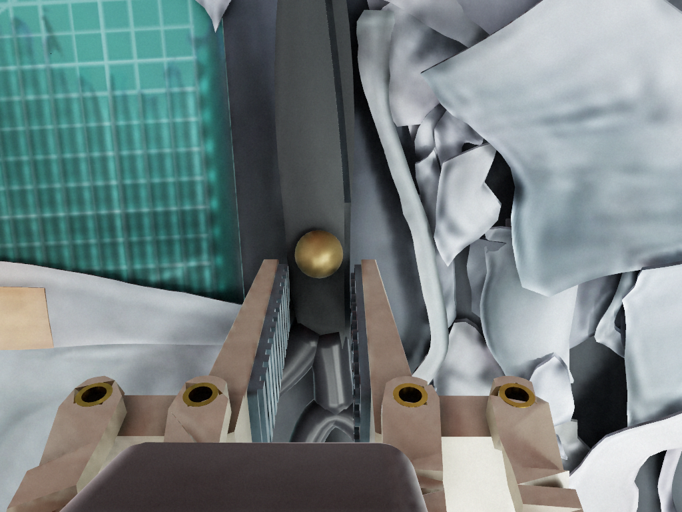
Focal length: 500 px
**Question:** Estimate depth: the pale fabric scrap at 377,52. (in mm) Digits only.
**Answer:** 160

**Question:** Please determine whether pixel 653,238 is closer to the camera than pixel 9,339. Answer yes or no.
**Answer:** yes

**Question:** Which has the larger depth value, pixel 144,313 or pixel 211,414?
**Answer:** pixel 144,313

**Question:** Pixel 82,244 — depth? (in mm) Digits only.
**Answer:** 179

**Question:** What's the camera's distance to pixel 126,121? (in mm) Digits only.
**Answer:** 173

